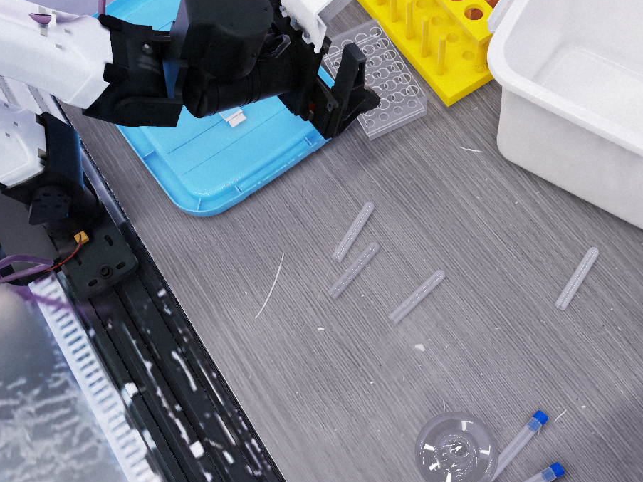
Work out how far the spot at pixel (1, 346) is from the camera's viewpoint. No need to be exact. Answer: Approx. 33 inches.
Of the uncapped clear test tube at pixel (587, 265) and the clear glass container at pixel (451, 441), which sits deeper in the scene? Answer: The uncapped clear test tube.
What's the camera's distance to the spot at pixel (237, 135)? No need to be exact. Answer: Approx. 35 inches.
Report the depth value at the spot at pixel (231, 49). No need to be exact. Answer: Approx. 24 inches.
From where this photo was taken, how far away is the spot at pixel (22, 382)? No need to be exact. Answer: Approx. 32 inches.
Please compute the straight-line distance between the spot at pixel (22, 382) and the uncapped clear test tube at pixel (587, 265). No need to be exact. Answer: Approx. 24 inches.
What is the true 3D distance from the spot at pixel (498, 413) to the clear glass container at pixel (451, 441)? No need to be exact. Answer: Approx. 4 inches.
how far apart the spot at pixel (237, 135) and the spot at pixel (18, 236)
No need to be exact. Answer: Approx. 11 inches.
